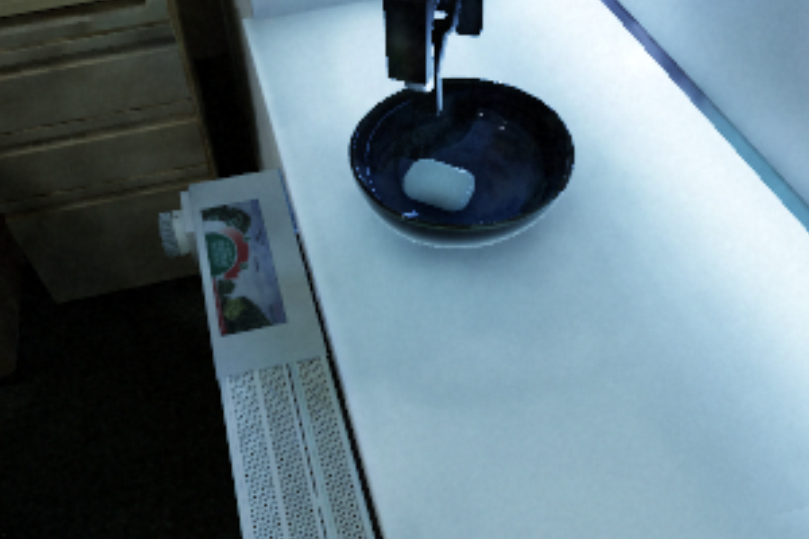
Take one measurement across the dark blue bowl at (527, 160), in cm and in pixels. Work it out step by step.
Actual span ≈ 18.6 cm
Opposite edges: (350, 163), (574, 163)
Apparent span = 574 − 350 = 224 px
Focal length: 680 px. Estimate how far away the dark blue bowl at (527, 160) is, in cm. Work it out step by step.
Depth = focal length × actual span ÷ apparent span = 680 × 18.6 ÷ 224 = 56.5 cm
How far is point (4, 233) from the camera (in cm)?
146.7
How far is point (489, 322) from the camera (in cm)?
54.4
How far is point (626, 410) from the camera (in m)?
0.49
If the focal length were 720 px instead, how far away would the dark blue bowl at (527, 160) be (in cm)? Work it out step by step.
Depth = focal length × actual span ÷ apparent span = 720 × 18.6 ÷ 224 = 59.8 cm
